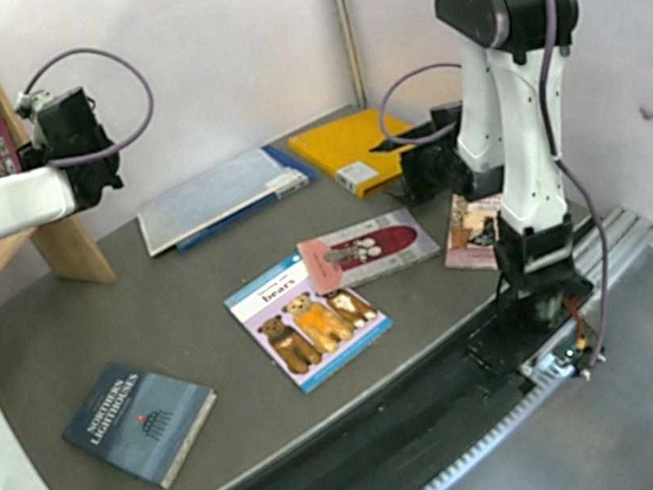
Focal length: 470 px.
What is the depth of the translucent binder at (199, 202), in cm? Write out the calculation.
Real size ≈ 33.0 cm
Edge pixels: (142, 233), (278, 161)
Size in the image = sqrt((278 - 142)^2 + (233 - 161)^2) = 154 px
Distance = focal length * real size / size in the image = 470 * 33.0 / 154 = 100.7 cm
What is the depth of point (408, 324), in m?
0.624
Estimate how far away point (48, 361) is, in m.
0.747
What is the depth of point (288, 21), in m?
0.981
